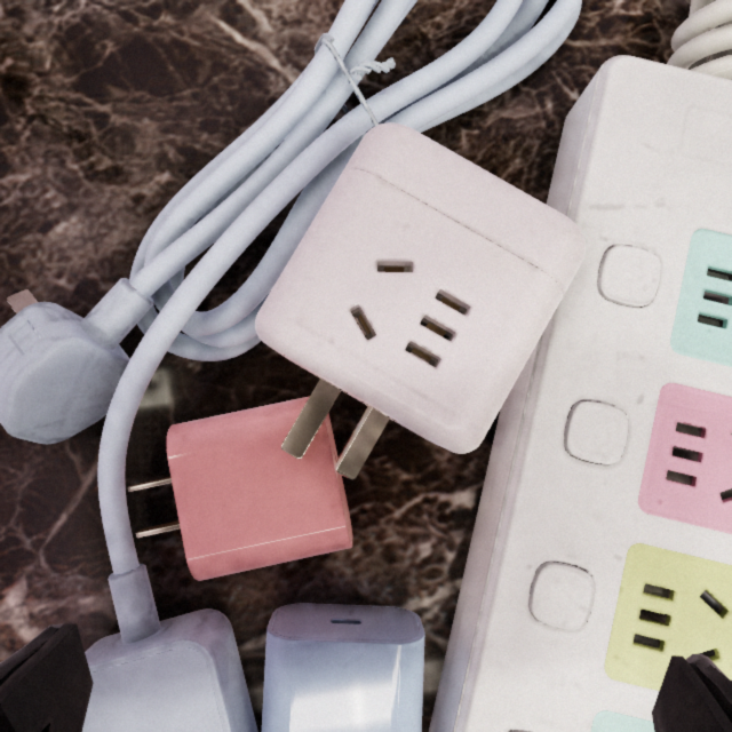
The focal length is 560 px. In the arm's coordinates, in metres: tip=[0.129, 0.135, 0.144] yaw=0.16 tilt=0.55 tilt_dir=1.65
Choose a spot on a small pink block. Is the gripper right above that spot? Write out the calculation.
Small pink block: at (291, 508)
Spot straight below the gripper: (361, 548)
Error right in the picture: about -0.020 m
Error up in the picture: about 0.016 m
Picture right, in the arm's axes = (cos(yaw), sin(yaw)) = (cos(0.16), sin(0.16)) = (0.987, 0.159)
Picture up, in the arm's axes = (-sin(yaw), cos(yaw)) = (-0.159, 0.987)
Move = error right * picture right + error up * picture up = -0.020 * (0.987, 0.159) + 0.016 * (-0.159, 0.987) = (-0.022, 0.013) m
New position = tip + move = (0.129, 0.135) + (-0.022, 0.013) = (0.107, 0.148) m
Distance to move = sqrt((-0.022)^2 + 0.013^2) = 0.026 m
Lined up (within 0.02 m)? 0.026 >= 0.02, so no
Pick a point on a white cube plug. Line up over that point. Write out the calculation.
White cube plug: at (475, 281)
Spot straight below the gripper: (361, 548)
Error right in the picture: about 0.020 m
Error up in the picture: about 0.070 m
Picture right, in the arm's axes = (cos(yaw), sin(yaw)) = (cos(0.16), sin(0.16)) = (0.987, 0.159)
Picture up, in the arm's axes = (-sin(yaw), cos(yaw)) = (-0.159, 0.987)
Move = error right * picture right + error up * picture up = 0.020 * (0.987, 0.159) + 0.070 * (-0.159, 0.987) = (0.009, 0.072) m
New position = tip + move = (0.129, 0.135) + (0.009, 0.072) = (0.138, 0.207) m
Distance to move = sqrt(0.009^2 + 0.072^2) = 0.073 m
Lined up before the move (within 0.02 m)? 0.073 >= 0.02, so no
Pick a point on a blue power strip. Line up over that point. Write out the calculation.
Blue power strip: at (66, 397)
Spot straight below the gripper: (361, 548)
Error right in the picture: about -0.080 m
Error up in the picture: about 0.042 m
Picture right, in the arm's axes = (cos(yaw), sin(yaw)) = (cos(0.16), sin(0.16)) = (0.987, 0.159)
Picture up, in the arm's axes = (-sin(yaw), cos(yaw)) = (-0.159, 0.987)
Move = error right * picture right + error up * picture up = -0.080 * (0.987, 0.159) + 0.042 * (-0.159, 0.987) = (-0.086, 0.029) m
New position = tip + move = (0.129, 0.135) + (-0.086, 0.029) = (0.043, 0.164) m
Distance to move = sqrt((-0.086)^2 + 0.029^2) = 0.091 m
Lined up before the move (within 0.02 m)? 0.091 >= 0.02, so no
